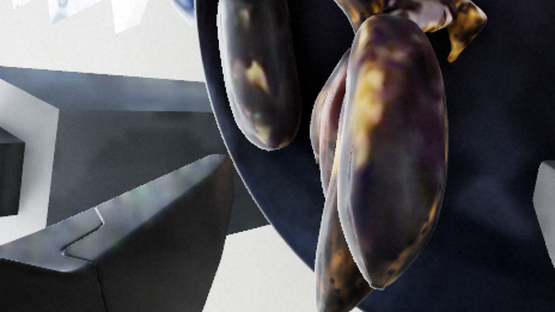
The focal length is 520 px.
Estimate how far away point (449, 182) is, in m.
0.22
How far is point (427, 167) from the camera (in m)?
0.13
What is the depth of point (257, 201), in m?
0.25
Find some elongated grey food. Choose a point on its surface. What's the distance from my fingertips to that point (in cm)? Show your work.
Where the fingertips would meet: pixel (384, 182), depth: about 11.2 cm
Elongated grey food: pixel (262, 59), depth: about 22.8 cm
Forward = object depth - fingertip depth = 22.8 - 11.2 = 11.6 cm
Right of the fingertips: about -4.6 cm
Down from the fingertips: about -5.0 cm
Total distance = sqrt(forward^2 + right^2 + down^2) = sqrt(11.6^2 + (-4.6)^2 + (-5.0)^2) = 13.4 cm
